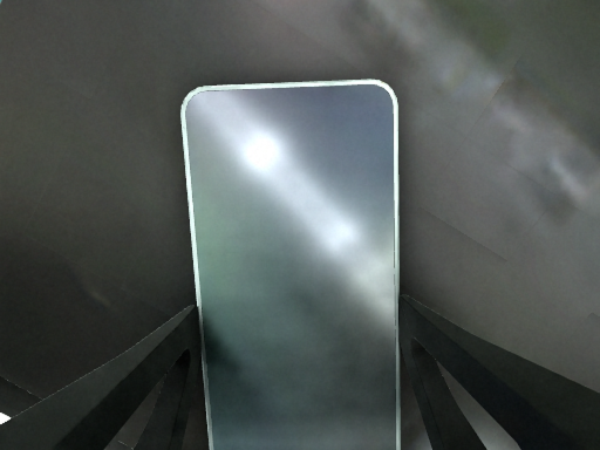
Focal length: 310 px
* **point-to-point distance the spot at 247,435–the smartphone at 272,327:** 43 mm
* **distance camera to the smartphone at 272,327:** 110 mm
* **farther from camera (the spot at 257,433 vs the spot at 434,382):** the spot at 257,433
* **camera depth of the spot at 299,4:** 112 mm
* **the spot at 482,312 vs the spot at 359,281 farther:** the spot at 482,312
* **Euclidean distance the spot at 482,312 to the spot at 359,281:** 63 mm
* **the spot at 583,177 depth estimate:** 119 mm
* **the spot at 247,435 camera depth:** 114 mm
